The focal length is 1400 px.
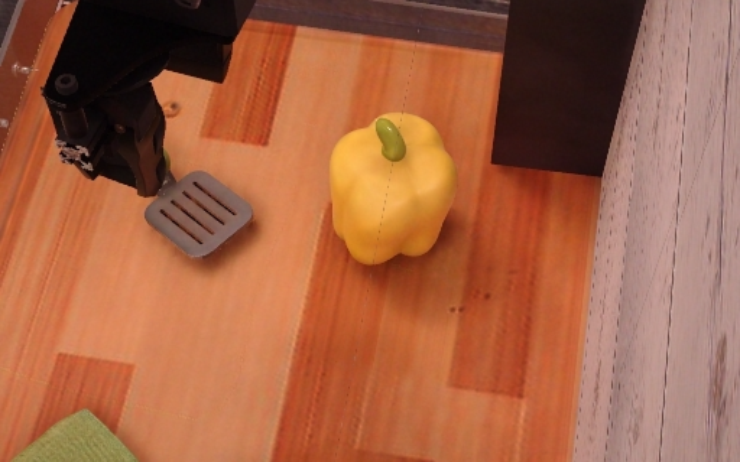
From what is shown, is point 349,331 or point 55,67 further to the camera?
point 349,331

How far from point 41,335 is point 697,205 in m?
0.33

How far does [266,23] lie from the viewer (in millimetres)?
624

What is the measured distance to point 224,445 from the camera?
1.703 ft

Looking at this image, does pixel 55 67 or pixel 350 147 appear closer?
pixel 55 67

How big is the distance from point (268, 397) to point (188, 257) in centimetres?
7.0

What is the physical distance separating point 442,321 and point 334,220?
0.06 m

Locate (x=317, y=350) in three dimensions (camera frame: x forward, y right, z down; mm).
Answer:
(539, -20, 46)

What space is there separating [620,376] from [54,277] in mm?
264

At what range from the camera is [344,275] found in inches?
21.92

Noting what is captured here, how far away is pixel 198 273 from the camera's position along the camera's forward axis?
557mm

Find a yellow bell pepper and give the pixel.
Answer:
(357, 199)

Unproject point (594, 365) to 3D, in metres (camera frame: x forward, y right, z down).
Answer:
(0.474, 0.076, 0.046)

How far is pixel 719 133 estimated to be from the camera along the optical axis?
0.26 metres

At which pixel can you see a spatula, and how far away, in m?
(188, 188), 0.575 m

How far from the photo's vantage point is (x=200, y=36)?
15.12 inches

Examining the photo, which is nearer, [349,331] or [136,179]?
[136,179]

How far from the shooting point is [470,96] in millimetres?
603

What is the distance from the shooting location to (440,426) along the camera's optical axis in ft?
1.71
